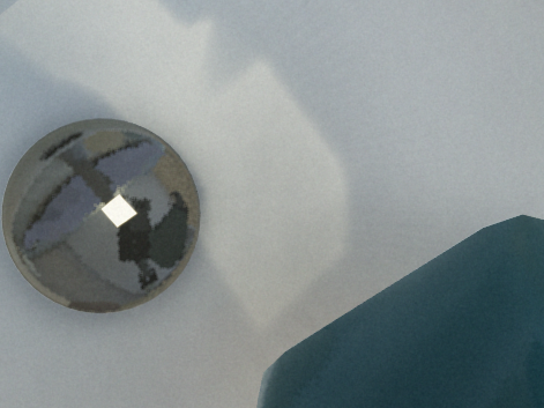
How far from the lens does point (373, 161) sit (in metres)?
0.225

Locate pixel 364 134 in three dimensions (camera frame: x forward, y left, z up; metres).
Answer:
(0.224, -0.034, 0.025)

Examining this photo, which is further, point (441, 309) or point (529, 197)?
point (529, 197)

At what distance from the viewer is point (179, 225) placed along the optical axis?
0.212 metres

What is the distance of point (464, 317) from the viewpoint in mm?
79

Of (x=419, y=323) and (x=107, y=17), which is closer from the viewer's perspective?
(x=419, y=323)

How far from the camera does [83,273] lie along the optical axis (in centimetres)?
20.9

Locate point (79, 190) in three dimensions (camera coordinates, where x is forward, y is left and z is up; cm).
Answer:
(20.6, 6.4, 0.5)

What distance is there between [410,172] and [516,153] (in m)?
0.040

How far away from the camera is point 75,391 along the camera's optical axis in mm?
225

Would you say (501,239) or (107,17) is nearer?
(501,239)

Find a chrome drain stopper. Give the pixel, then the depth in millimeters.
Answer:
(125, 186), 207 millimeters

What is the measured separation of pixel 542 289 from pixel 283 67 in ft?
0.530

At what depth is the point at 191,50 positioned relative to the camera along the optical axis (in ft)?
0.728

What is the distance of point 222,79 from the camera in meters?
0.223

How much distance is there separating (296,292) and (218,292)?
2.8 centimetres

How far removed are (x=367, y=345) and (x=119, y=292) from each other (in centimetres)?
13.9

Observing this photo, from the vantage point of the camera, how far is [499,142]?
0.737ft
